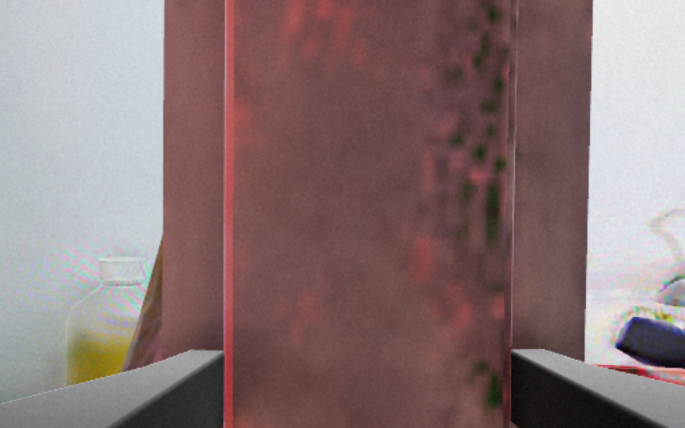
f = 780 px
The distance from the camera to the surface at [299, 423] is 10.3 cm.
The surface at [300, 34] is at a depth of 10.1 cm.
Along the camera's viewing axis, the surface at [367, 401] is 10.3 cm out.
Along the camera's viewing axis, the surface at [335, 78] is 10.1 cm out.
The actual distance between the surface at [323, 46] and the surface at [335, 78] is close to 0.4 cm.
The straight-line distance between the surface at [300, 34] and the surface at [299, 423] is 5.1 cm.
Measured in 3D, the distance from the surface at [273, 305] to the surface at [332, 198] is 1.6 cm.
